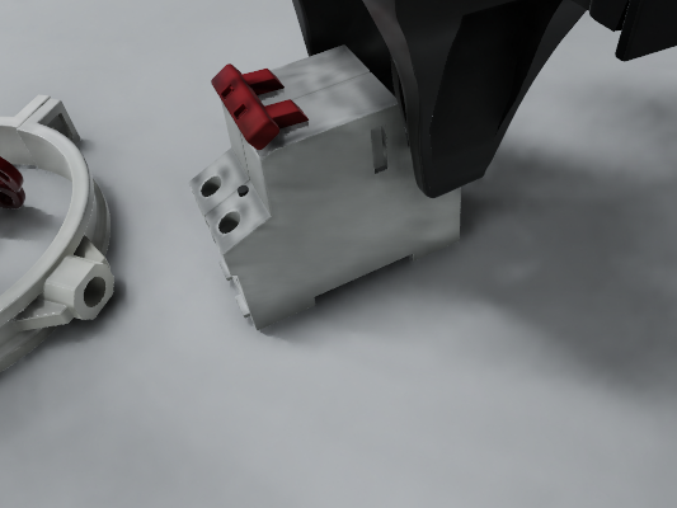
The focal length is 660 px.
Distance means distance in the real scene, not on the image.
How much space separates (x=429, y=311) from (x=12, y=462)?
12.5 centimetres

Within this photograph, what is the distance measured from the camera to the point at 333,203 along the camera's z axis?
0.18 meters

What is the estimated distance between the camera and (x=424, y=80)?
138mm

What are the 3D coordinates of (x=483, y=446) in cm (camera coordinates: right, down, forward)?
(3.8, 5.0, 17.2)

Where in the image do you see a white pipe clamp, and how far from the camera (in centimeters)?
(19, 316), 20.3 centimeters

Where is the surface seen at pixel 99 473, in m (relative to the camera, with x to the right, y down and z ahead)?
(-0.064, 0.059, 0.181)

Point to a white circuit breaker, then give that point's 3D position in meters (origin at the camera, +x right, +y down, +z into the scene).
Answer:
(314,188), at (-0.006, -0.018, 0.176)

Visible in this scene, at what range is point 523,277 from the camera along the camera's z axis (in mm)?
207

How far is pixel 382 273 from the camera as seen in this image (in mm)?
215

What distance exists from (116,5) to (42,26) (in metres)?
0.04

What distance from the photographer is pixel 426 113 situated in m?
0.15

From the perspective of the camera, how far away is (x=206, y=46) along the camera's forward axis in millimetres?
324

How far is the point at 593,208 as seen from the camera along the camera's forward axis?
223 mm

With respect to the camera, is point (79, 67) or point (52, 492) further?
point (79, 67)

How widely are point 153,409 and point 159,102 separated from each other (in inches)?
6.11

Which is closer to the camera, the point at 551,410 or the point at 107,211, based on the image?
the point at 551,410

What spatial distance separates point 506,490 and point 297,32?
23.9 cm

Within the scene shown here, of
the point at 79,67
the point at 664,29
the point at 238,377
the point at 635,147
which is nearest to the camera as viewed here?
the point at 664,29

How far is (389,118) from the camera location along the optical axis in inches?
6.71
